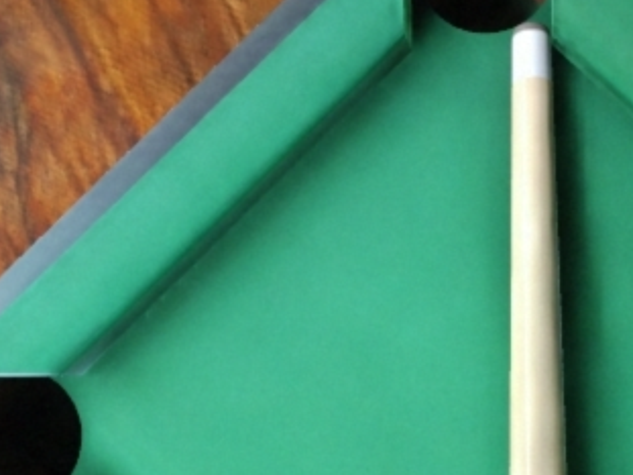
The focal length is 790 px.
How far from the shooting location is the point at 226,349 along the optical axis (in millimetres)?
218

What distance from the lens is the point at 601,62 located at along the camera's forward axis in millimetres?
194

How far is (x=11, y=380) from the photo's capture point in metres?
0.245

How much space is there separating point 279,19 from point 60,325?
0.095 m

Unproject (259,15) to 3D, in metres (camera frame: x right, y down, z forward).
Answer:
(-0.018, -0.078, 0.302)

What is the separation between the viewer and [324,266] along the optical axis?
21.6 centimetres

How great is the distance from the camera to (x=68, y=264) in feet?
0.705

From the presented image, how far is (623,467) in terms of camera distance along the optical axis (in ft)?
0.604

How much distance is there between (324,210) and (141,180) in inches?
1.79

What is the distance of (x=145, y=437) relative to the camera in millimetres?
219

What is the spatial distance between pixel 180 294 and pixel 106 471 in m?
0.050

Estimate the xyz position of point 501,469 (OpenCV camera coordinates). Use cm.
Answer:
(4.7, 5.9, 19.2)

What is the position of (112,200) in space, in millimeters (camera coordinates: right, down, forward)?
(-50, -9, 219)

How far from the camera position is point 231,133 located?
0.211m

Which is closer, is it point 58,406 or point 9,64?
point 58,406

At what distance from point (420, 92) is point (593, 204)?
0.185ft

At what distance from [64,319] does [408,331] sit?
0.084 meters

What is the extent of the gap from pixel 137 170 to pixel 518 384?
0.111 m

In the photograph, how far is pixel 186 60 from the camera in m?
0.306
